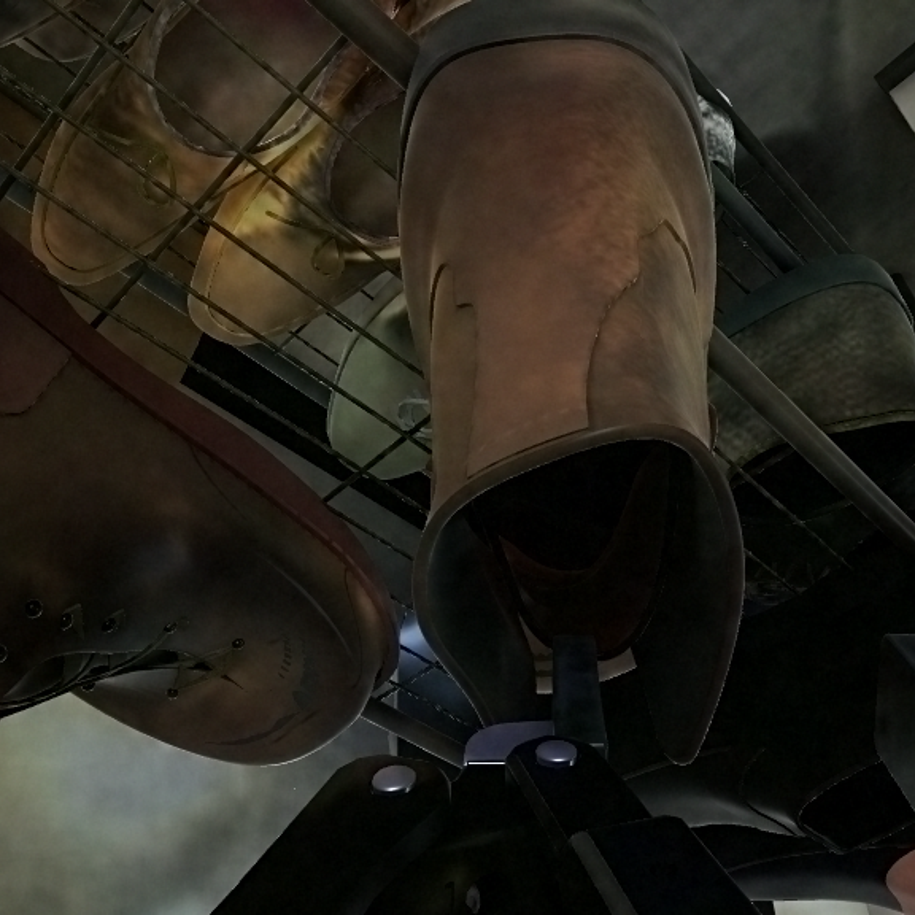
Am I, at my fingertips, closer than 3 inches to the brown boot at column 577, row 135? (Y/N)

N

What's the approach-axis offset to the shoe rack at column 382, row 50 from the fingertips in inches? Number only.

5.3

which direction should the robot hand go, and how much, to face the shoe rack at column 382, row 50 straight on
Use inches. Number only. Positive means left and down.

[+3.1, -5.1]

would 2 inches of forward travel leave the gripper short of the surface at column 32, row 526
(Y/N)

Y

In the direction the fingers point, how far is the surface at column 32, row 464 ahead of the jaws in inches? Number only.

4.9

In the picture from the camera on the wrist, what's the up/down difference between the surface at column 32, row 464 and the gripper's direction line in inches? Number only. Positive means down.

-0.4

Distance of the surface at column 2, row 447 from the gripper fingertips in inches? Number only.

9.0

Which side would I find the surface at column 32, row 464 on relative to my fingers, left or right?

left

